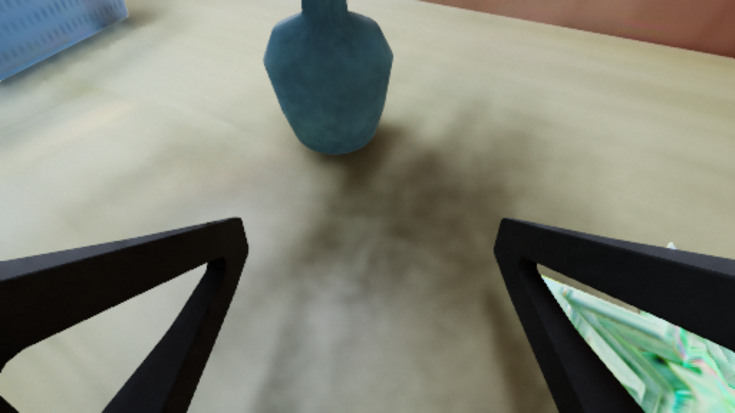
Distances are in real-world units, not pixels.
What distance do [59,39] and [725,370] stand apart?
0.55 metres

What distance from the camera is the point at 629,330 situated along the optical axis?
11.2 cm

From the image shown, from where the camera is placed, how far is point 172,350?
65 millimetres

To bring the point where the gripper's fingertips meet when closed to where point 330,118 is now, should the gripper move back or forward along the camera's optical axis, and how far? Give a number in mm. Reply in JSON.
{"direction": "forward", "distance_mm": 65}

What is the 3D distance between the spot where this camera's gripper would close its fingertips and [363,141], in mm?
111

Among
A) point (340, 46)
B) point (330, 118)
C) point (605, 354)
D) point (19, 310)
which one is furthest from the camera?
point (330, 118)

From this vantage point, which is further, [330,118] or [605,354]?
[330,118]

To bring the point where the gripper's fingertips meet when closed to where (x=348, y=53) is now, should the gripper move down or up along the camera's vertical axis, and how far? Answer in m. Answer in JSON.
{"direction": "up", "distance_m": 0.089}

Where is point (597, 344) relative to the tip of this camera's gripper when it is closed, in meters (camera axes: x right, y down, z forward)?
(0.093, 0.047, 0.015)

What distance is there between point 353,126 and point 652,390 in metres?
0.18

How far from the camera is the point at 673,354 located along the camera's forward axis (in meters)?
0.11

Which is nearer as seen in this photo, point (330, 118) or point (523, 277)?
point (523, 277)

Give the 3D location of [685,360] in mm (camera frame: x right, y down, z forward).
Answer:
(128, 62, 106)

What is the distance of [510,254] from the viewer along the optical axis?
0.08 metres

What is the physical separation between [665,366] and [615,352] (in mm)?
15

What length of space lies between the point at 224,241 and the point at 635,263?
0.10 meters

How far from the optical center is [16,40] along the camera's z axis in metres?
0.24

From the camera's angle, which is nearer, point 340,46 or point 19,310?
point 19,310

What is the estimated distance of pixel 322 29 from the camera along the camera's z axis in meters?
0.14

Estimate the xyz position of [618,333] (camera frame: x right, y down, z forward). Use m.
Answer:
(0.106, 0.054, 0.112)

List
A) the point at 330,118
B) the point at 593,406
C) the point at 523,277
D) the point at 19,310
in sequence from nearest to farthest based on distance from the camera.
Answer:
the point at 19,310 → the point at 593,406 → the point at 523,277 → the point at 330,118

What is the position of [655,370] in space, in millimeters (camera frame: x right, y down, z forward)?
(113, 65, 104)

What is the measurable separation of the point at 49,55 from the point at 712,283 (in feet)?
1.55

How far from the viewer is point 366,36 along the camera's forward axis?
14.4 cm

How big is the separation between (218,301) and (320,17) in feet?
0.47

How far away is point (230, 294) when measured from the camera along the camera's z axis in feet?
0.27

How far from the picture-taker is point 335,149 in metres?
0.18
